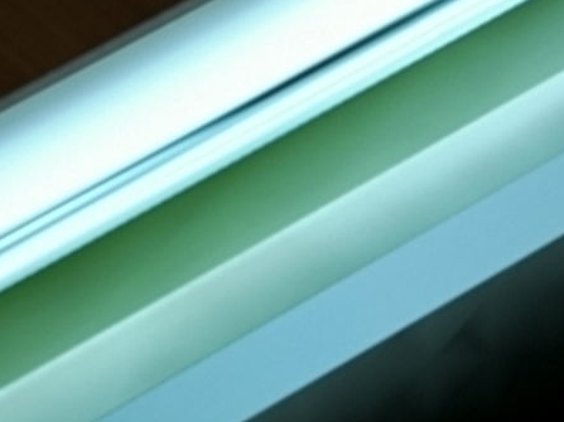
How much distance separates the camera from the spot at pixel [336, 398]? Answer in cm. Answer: Approximately 170 centimeters.
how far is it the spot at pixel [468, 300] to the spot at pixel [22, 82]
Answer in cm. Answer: About 165 centimeters apart.
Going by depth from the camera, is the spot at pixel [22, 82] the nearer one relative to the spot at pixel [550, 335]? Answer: no
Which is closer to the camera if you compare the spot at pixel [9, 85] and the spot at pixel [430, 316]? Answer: I'd say the spot at pixel [430, 316].
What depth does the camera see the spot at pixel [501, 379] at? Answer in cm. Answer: About 176 centimeters from the camera.
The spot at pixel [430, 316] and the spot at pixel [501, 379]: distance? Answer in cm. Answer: That's roughly 6 centimeters.
